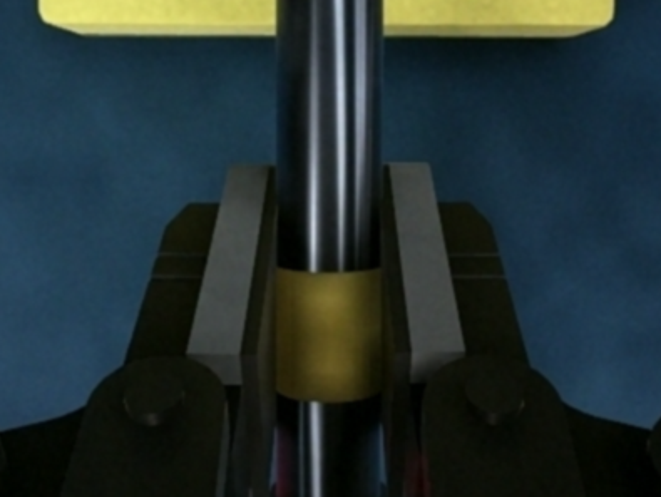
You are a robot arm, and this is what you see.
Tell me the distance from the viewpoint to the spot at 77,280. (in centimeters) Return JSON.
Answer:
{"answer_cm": 18.0}
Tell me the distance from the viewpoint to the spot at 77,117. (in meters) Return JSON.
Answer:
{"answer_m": 0.176}
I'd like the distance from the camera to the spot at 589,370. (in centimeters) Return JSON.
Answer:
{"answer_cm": 18.2}
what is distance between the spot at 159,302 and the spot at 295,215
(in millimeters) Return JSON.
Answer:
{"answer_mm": 18}
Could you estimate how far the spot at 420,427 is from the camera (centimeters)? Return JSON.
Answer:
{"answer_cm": 8.0}
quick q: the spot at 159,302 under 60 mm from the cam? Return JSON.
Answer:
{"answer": false}
